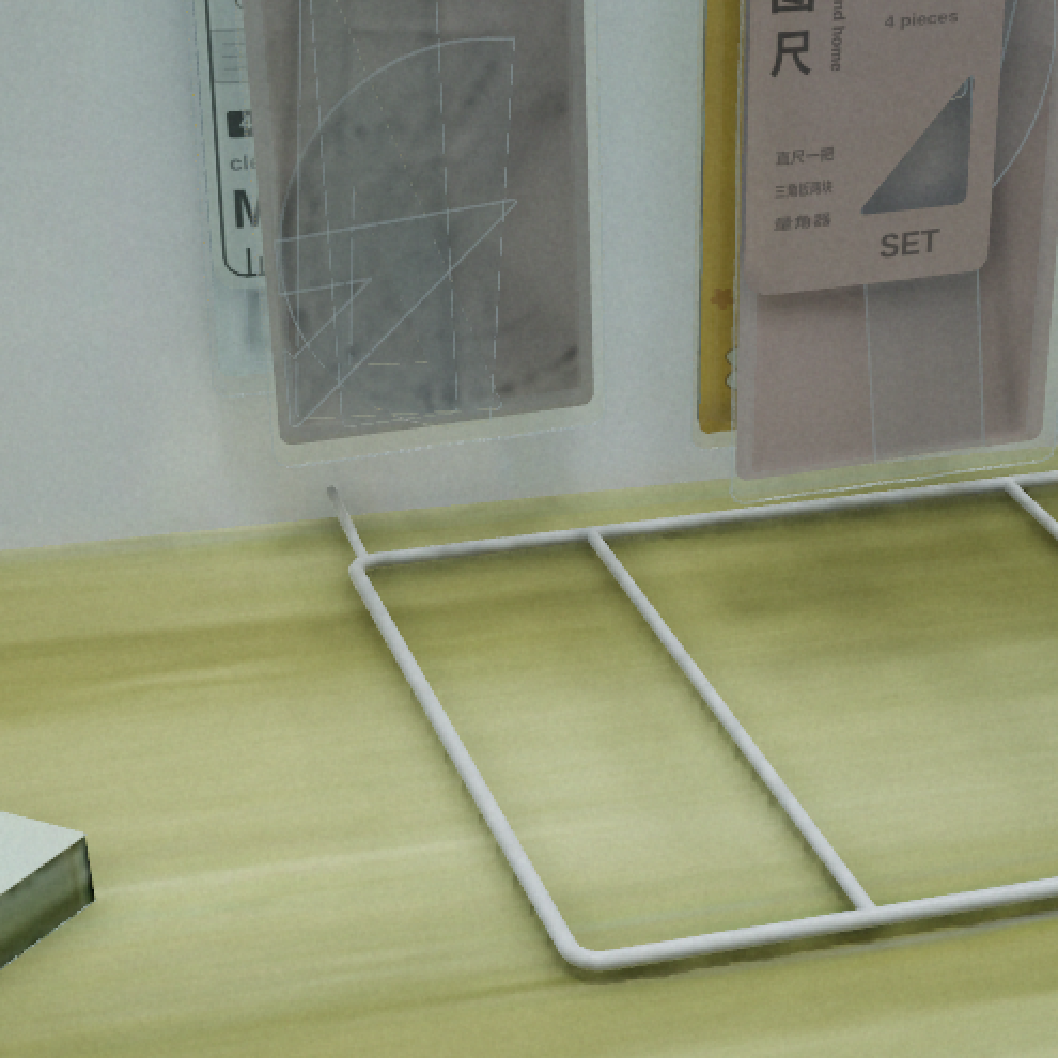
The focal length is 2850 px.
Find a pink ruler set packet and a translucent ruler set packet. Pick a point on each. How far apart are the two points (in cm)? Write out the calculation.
Pink ruler set packet: pixel (973, 99), depth ≈ 64.5 cm
Translucent ruler set packet: pixel (417, 223), depth ≈ 67.1 cm
Gap in the image plane ≈ 13.0 cm
Depth gap = 67.1 − 64.5 = 2.6 cm
Total distance = √(gap in the image plane² + depth gap²) = √(13.0² + 2.6²) = 13.3 cm
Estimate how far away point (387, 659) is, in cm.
71.7
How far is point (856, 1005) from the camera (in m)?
0.586
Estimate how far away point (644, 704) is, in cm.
69.8
